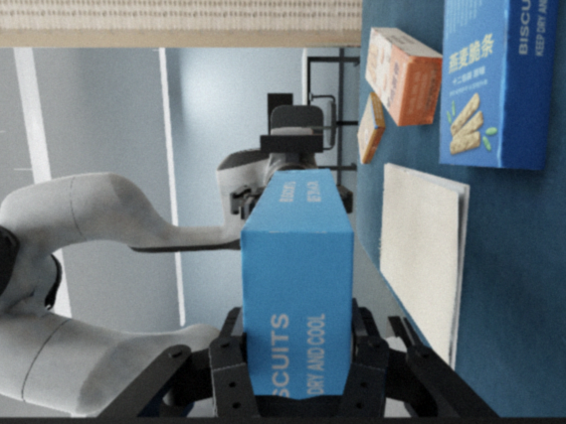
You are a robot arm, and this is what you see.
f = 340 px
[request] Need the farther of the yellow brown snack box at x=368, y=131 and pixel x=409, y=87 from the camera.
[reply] yellow brown snack box at x=368, y=131
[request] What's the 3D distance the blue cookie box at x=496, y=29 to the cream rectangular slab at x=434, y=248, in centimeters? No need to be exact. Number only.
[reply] 26
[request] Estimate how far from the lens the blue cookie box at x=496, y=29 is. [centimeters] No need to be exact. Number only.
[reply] 22
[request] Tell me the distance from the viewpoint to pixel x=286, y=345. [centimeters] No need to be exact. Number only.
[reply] 16
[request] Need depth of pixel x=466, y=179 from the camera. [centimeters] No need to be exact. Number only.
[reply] 34
